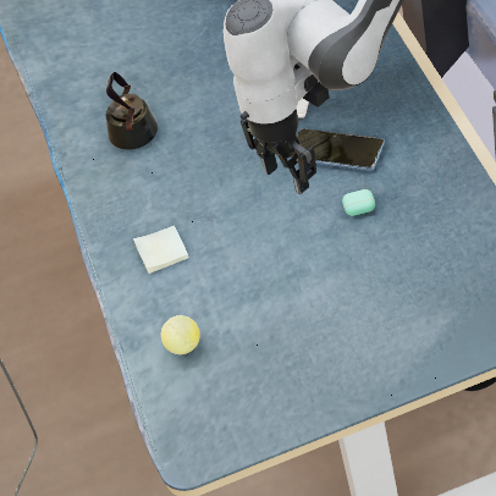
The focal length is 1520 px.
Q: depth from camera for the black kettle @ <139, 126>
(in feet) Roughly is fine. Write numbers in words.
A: nine feet
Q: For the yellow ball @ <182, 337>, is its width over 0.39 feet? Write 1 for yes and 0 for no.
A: 0
